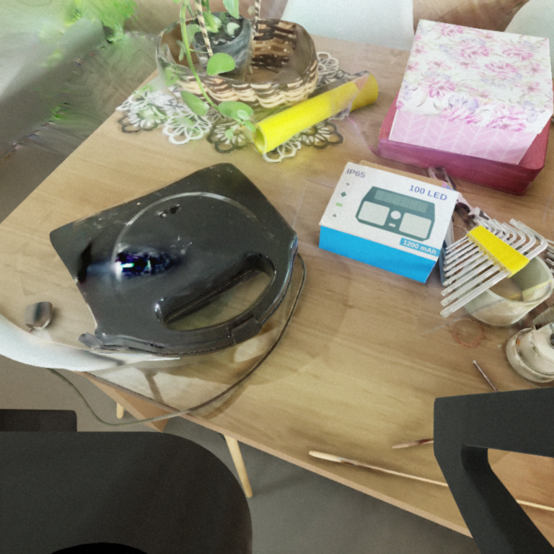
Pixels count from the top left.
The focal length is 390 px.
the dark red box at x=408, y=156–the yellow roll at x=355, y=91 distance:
0.153 meters
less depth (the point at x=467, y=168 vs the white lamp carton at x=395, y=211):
the white lamp carton at x=395, y=211
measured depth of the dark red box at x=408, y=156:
0.598 meters
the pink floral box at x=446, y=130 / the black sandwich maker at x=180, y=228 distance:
0.374 meters
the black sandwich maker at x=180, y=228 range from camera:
0.433 meters
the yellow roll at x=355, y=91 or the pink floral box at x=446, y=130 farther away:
the yellow roll
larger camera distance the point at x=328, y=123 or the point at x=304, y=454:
the point at x=328, y=123
